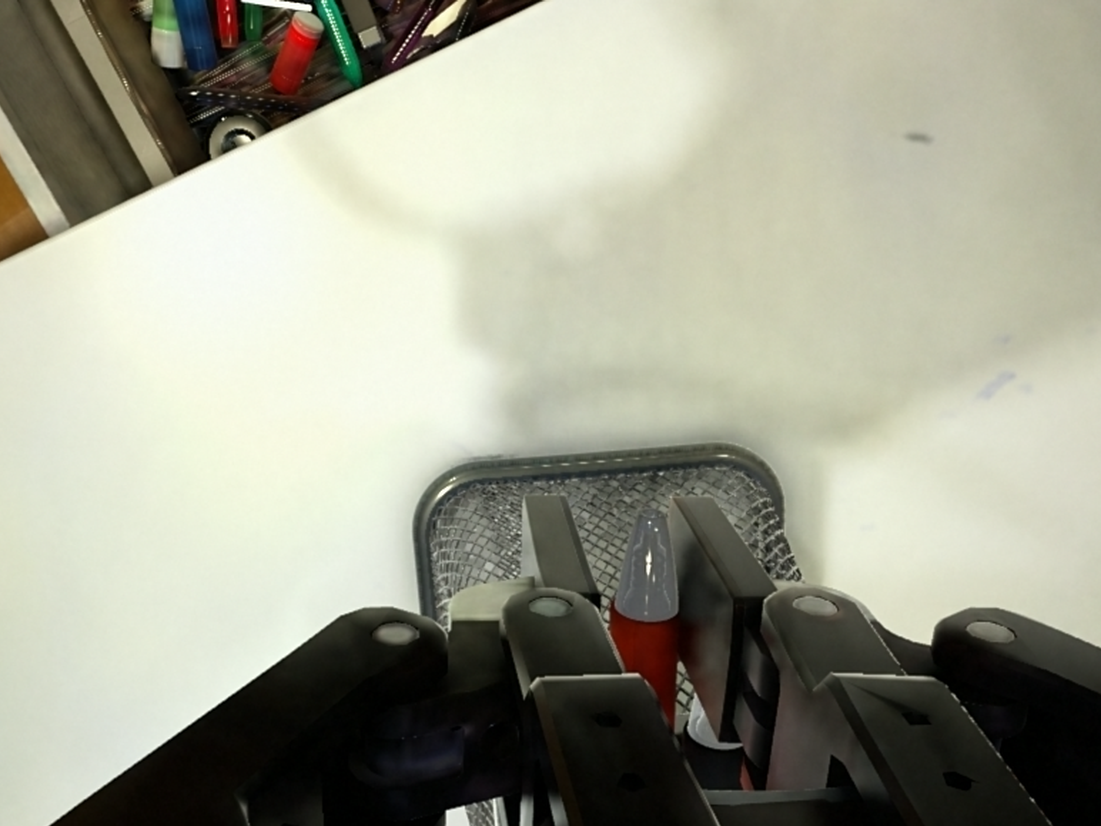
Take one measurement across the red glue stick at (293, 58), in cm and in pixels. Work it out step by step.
True span ~ 4.3 cm
Endpoints: (280, 92), (311, 14)
Span in pixels = sqrt((311 - 280)**2 + (92 - 14)**2) = 84 px
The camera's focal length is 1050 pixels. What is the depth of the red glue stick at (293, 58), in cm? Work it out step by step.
Depth = focal length * true span / span in pixels = 1050 * 4.3 / 84 = 53.8 cm
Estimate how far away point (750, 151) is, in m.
0.254
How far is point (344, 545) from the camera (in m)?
0.284
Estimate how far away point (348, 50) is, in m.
0.534
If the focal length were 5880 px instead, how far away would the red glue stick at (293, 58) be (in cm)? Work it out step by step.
Depth = focal length * true span / span in pixels = 5880 * 4.3 / 84 = 301.0 cm
